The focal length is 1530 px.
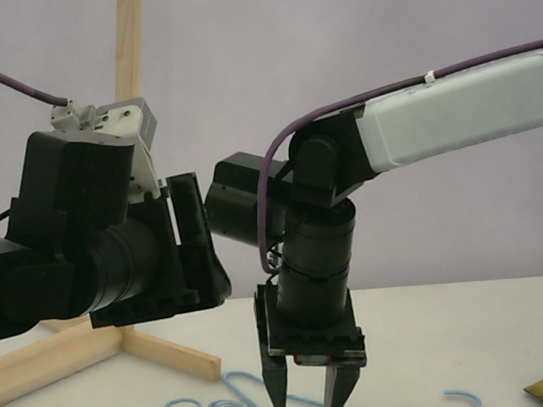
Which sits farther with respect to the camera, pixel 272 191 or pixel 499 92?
pixel 272 191

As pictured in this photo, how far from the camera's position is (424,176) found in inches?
75.02

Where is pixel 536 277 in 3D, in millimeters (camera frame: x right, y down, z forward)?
(344, 96, 1982)

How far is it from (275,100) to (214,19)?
12.5 centimetres

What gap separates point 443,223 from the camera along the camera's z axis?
1932mm

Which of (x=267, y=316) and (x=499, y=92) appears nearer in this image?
(x=499, y=92)

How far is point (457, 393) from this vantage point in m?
1.60

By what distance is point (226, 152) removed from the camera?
1823 mm

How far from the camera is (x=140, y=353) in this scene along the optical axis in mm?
1681

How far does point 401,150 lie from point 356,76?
2.199ft

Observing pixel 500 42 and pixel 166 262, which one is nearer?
pixel 166 262

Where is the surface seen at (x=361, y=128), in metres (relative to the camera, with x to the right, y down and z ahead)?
(0.069, -0.058, 1.185)

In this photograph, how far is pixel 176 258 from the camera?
1.09 m

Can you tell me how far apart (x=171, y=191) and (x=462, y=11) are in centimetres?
83.4

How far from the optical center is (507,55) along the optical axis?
1156 mm

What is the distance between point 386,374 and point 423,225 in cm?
31.1

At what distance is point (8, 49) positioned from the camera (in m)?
1.71
